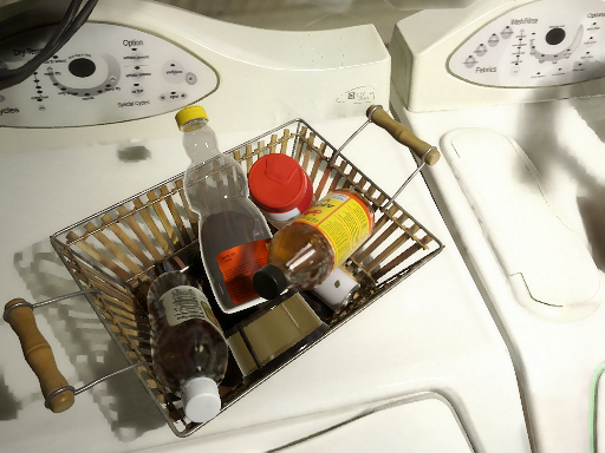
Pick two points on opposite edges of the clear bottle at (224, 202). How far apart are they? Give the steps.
Physical span ≈ 21.7 cm
Opposite edges: (202, 118), (252, 305)
Span in pixels = √((252 − 202)² + (305 − 118)²) = 194 px
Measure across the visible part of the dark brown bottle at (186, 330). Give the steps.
Physical span ≈ 6.3 cm
Opposite edges: (150, 342), (217, 321)
Span in pixels = √((217 − 150)² + (342 − 321)²) = 70 px
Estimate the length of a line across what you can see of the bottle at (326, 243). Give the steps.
Physical span ≈ 6.8 cm
Opposite edges: (302, 212), (342, 264)
Span in pixels = √((342 − 302)² + (264 − 212)²) = 66 px
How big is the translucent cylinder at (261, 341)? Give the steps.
Physical span ≈ 8.3 cm
Opposite edges: (235, 359), (311, 309)
Span in pixels = √((311 − 235)² + (359 − 309)²) = 91 px
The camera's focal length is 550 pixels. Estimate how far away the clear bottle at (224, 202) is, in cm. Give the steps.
Depth = focal length × physical span / span in pixels = 550 × 21.7 / 194 = 61.5 cm
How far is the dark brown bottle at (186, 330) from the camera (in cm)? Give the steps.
Depth = focal length × physical span / span in pixels = 550 × 6.3 / 70 = 49.5 cm
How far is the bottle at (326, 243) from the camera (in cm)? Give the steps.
Depth = focal length × physical span / span in pixels = 550 × 6.8 / 66 = 56.7 cm
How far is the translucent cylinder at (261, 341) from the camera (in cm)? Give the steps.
Depth = focal length × physical span / span in pixels = 550 × 8.3 / 91 = 50.2 cm
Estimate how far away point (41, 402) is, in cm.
55.4
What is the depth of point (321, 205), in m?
0.591
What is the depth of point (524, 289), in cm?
66.7
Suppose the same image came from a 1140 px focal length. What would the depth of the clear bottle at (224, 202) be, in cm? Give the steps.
Depth = focal length × physical span / span in pixels = 1140 × 21.7 / 194 = 127.5 cm
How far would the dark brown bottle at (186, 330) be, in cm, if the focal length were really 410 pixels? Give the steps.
Depth = focal length × physical span / span in pixels = 410 × 6.3 / 70 = 36.9 cm
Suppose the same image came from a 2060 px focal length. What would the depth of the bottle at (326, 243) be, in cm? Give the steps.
Depth = focal length × physical span / span in pixels = 2060 × 6.8 / 66 = 212.2 cm
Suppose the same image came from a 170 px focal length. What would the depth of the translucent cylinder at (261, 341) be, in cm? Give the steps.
Depth = focal length × physical span / span in pixels = 170 × 8.3 / 91 = 15.5 cm
